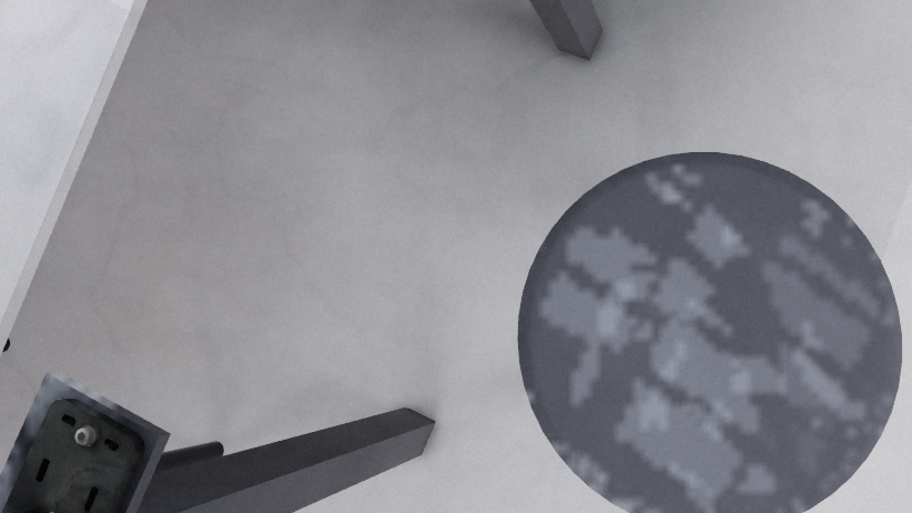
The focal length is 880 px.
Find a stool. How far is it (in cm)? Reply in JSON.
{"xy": [747, 349], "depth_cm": 75.3}
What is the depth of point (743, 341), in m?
0.755
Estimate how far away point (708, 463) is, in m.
0.747
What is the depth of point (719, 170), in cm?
78.0
